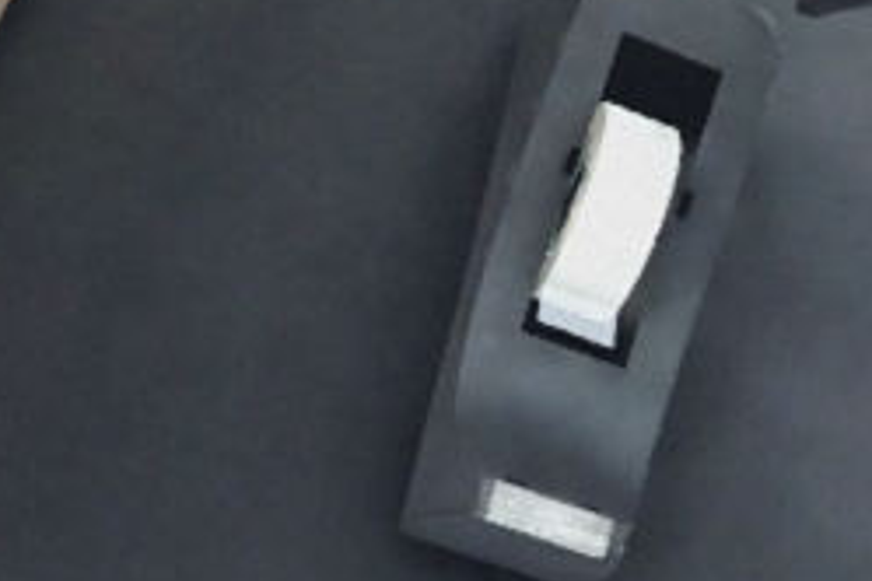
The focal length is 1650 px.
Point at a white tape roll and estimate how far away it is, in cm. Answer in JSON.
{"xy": [579, 285], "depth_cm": 38.1}
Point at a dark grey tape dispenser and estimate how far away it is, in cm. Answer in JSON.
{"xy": [513, 484], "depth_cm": 34.8}
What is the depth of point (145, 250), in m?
0.402
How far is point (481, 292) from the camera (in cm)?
38.2
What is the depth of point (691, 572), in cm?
42.2
